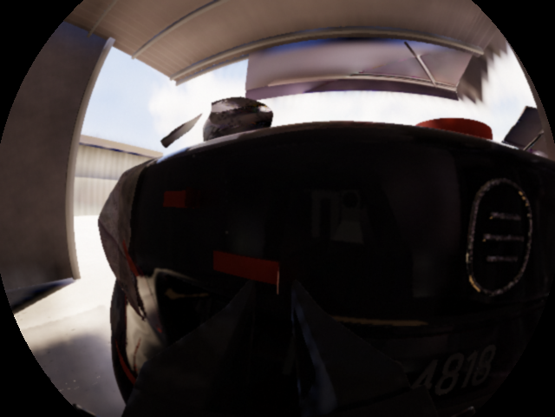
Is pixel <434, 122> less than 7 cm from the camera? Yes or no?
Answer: No.
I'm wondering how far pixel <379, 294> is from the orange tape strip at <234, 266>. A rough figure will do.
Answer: 10 cm.
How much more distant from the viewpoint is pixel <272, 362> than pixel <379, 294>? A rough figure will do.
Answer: 7 cm.
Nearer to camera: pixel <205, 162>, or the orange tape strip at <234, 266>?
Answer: The orange tape strip at <234, 266>.
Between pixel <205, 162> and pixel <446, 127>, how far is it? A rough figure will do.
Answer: 22 cm.
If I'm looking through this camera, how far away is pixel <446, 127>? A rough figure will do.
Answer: 12 cm.
